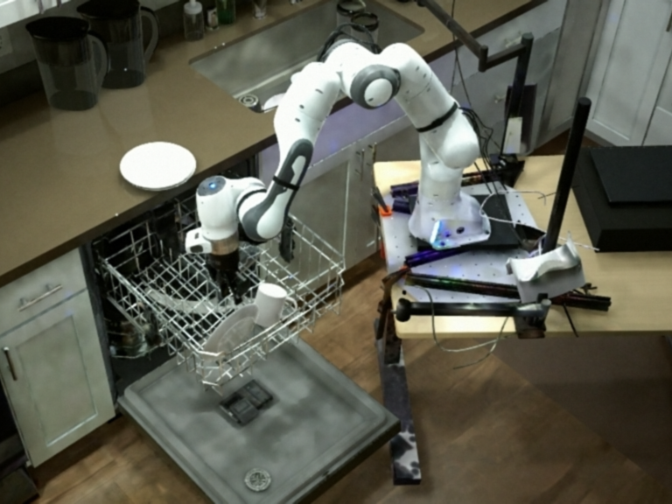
- Please report the distance between the lens and the white cabinet door seen at <72, 378>.
- 2.80m
- Less than 2m between the lens and the point at <605, 246>? Yes or no?
- no
- From this vantage point, how far off is the dishwasher rack seen at <166, 231>?
- 2.83m
- Distance from camera to the point at <158, 353>: does it exceed 8m? Yes or no?
- no
- depth of the point at <473, 473>
- 3.07m
